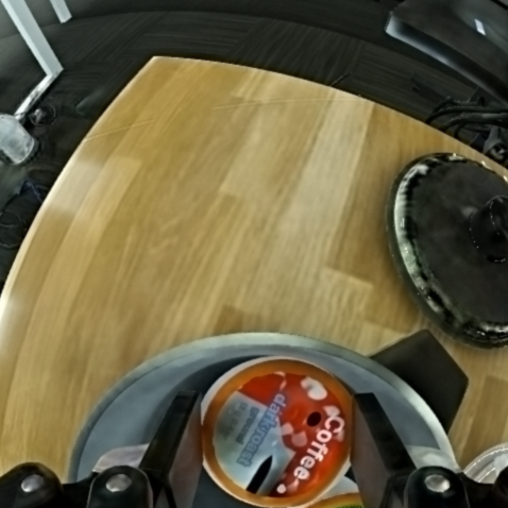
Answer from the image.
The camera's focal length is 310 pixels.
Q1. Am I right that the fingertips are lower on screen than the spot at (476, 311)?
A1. Yep

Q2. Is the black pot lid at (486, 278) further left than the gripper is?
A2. Nope

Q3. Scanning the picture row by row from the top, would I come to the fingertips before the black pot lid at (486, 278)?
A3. Nope

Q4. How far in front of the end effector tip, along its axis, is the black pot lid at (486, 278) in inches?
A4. 1.9 inches

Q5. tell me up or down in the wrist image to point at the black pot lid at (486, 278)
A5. Up

